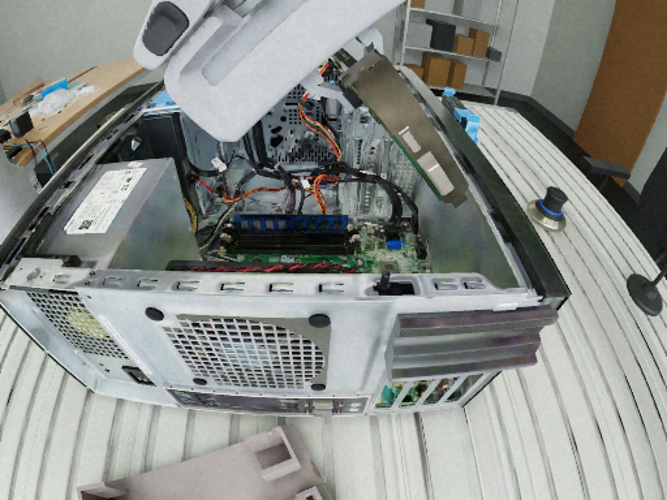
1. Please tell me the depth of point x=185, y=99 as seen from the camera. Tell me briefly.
About 7.2in.
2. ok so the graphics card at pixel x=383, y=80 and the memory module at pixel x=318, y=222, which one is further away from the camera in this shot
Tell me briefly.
Farther: the memory module
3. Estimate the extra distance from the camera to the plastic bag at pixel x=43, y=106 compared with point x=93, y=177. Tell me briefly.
Close to 26.7in.
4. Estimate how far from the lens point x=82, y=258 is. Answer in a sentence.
It's roughly 6.7in from the lens.
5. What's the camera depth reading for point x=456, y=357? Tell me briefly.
Approximately 6.2in.
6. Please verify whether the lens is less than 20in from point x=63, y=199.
yep
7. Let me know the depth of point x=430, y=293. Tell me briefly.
Close to 5.7in.
